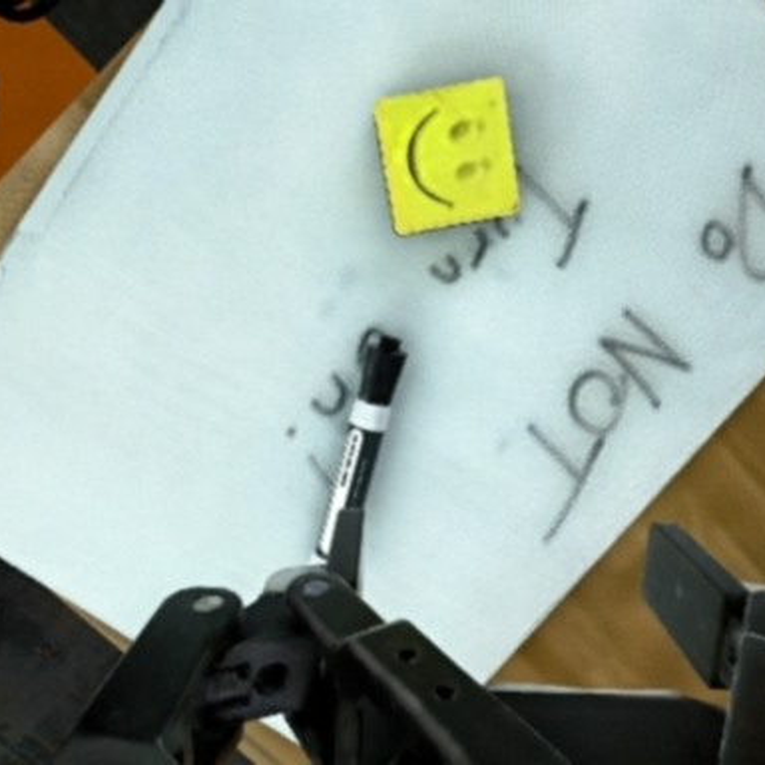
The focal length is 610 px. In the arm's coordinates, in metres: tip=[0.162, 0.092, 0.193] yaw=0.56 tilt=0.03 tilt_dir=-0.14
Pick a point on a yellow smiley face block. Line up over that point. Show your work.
Yellow smiley face block: pixel (449, 136)
Spot straight below the gripper: (454, 424)
Gap right in the picture ~ -0.012 m
Gap up in the picture ~ 0.121 m
Picture right, in the arm's axes = (cos(yaw), sin(yaw)) = (cos(0.56), sin(0.56)) = (0.847, 0.531)
Picture up, in the arm's axes = (-sin(yaw), cos(yaw)) = (-0.531, 0.847)
Move = gap right * picture right + gap up * picture up = -0.012 * (0.847, 0.531) + 0.121 * (-0.531, 0.847) = (-0.074, 0.096) m
Target = tip + move = (0.162, 0.092) + (-0.074, 0.096) = (0.088, 0.188) m
Distance to move = sqrt((-0.074)**2 + 0.096**2) = 0.121 m
Lined up already (within 0.02 m)? 0.121 >= 0.02, so no
